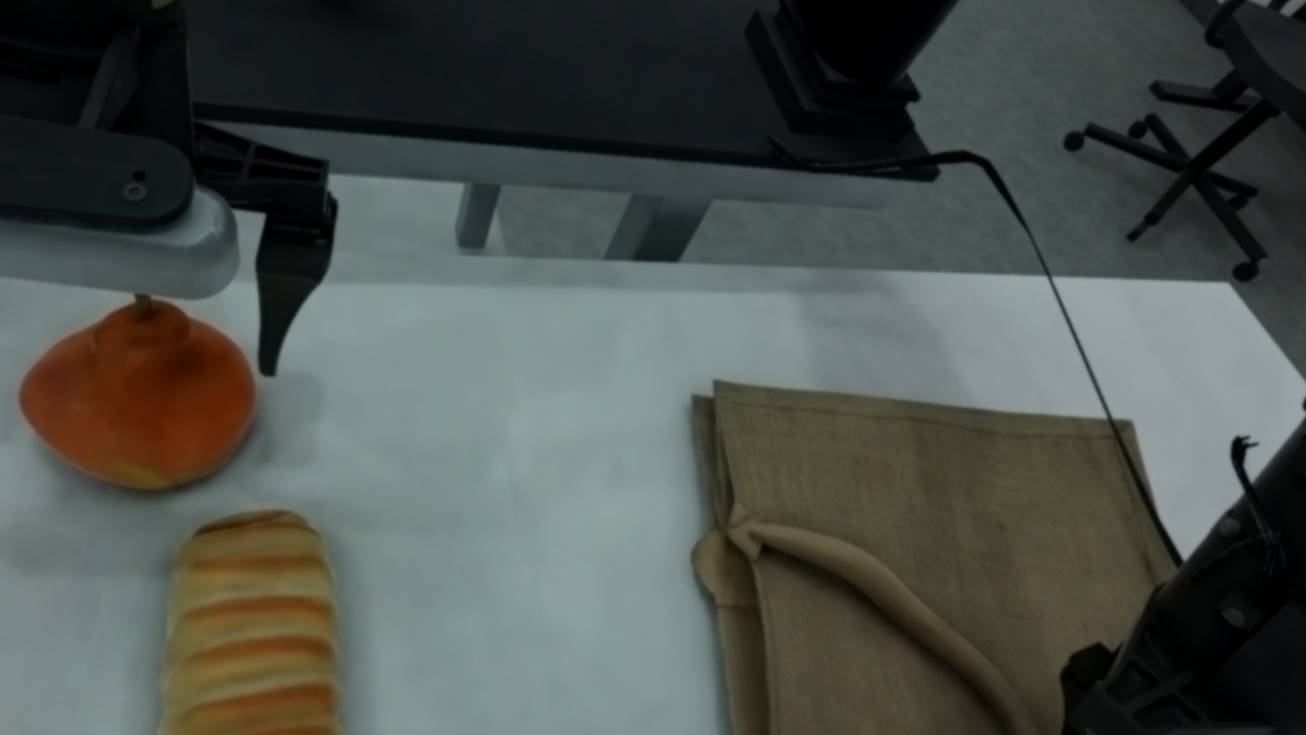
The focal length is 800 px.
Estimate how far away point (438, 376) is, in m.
0.439
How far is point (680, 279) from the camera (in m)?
0.537
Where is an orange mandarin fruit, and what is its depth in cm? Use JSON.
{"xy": [144, 368], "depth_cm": 32.5}
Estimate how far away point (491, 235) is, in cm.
119.0
